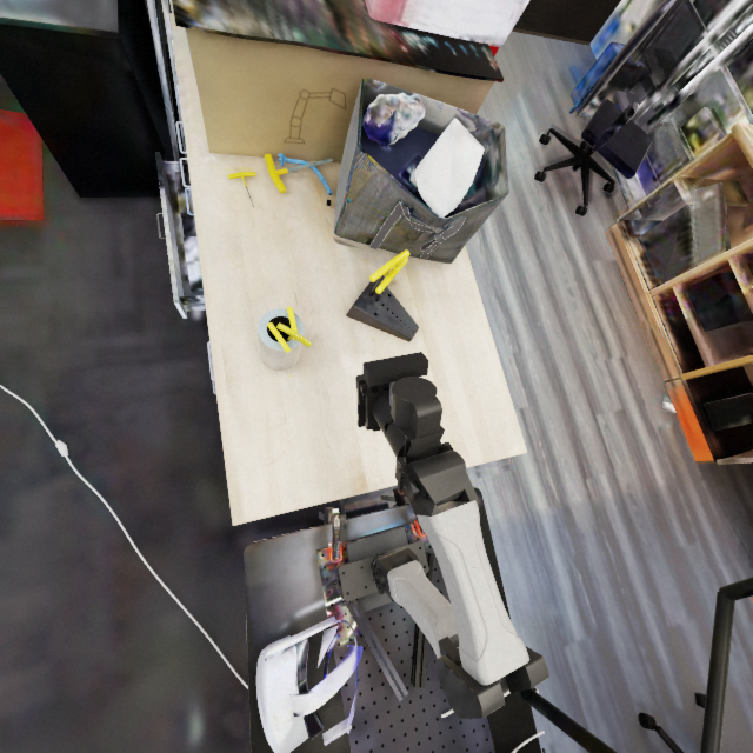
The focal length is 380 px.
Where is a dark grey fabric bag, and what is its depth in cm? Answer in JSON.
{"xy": [391, 112], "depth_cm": 87.3}
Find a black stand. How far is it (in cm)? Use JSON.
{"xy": [365, 306], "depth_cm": 103.1}
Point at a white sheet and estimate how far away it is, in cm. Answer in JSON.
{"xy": [435, 177], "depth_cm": 88.2}
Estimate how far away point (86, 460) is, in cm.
153.1
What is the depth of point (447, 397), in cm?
107.1
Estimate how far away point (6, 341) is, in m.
1.569
